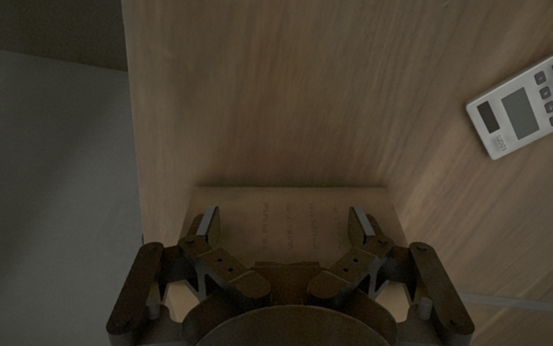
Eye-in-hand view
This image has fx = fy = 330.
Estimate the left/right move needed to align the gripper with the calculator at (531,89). right 150 millimetres
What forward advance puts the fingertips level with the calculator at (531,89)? approx. 7 millimetres
